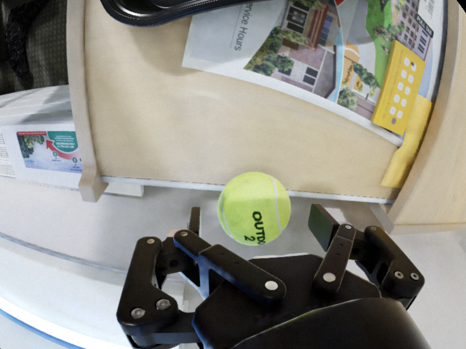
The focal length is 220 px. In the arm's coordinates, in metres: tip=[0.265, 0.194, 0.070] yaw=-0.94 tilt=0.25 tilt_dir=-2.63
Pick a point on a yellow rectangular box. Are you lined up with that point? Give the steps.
Yellow rectangular box: at (400, 99)
Where the gripper would land: (248, 179)
Gap right in the image ≈ 0.152 m
Gap up in the image ≈ 0.102 m
Image right, in the arm's axes = (cos(yaw), sin(yaw)) = (cos(-0.94), sin(-0.94)) = (0.590, -0.808)
Image up, in the arm's axes = (-sin(yaw), cos(yaw)) = (0.808, 0.590)
Move = gap right · image right + gap up · image up = 0.152 · (0.590, -0.808) + 0.102 · (0.808, 0.590) = (0.172, -0.063) m
Target = tip + move = (0.265, 0.194) + (0.172, -0.063) = (0.437, 0.131) m
Distance to move = √(0.172² + (-0.063)²) = 0.183 m
Lined up (within 0.02 m)? 0.183 ≥ 0.02, so no
